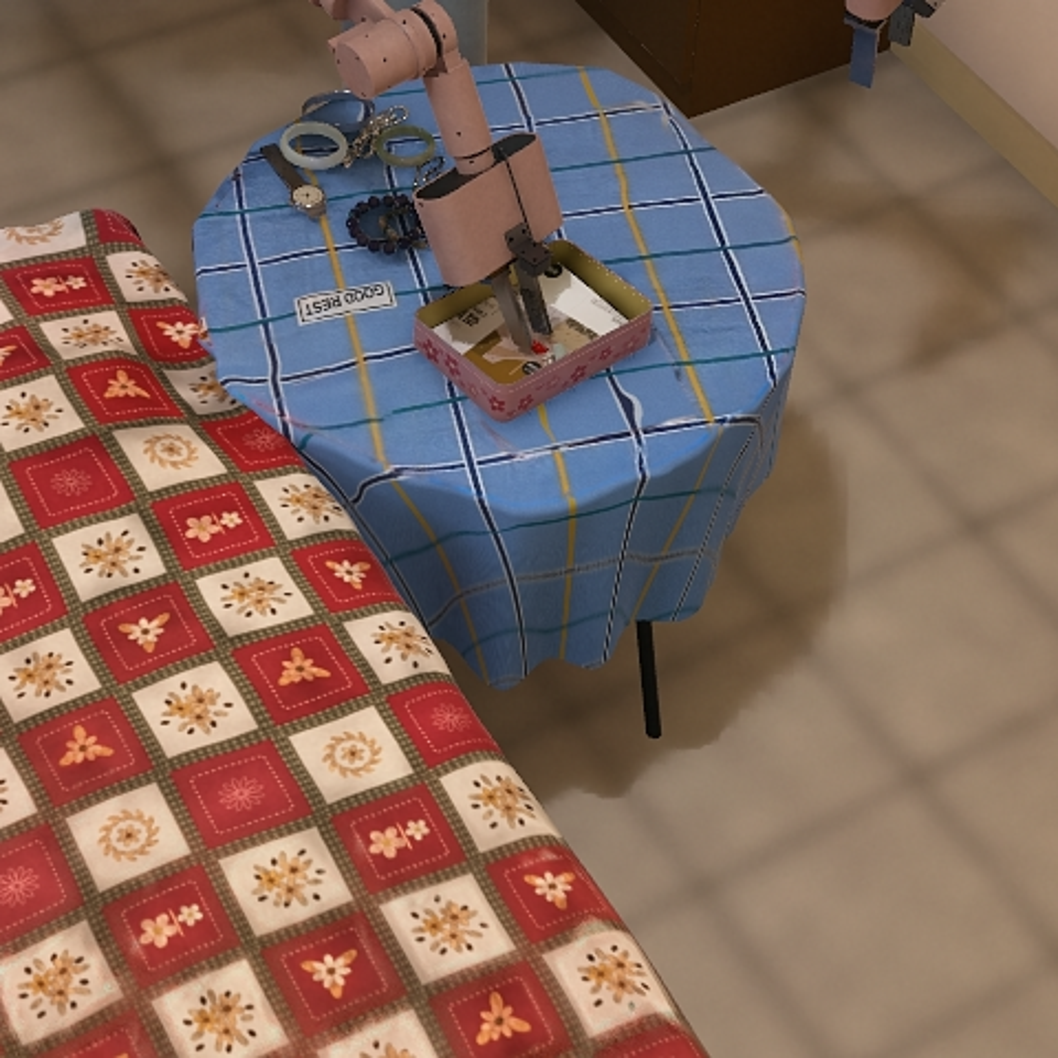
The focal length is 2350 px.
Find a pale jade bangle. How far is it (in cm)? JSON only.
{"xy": [340, 155], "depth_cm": 256.4}
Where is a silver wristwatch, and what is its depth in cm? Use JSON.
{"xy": [305, 195], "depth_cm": 251.4}
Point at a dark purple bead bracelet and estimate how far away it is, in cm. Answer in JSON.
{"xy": [355, 230], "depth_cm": 248.3}
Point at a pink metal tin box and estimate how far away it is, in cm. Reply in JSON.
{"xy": [624, 336], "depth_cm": 238.1}
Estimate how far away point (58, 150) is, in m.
3.450
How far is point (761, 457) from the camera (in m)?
2.637
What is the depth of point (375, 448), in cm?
230.1
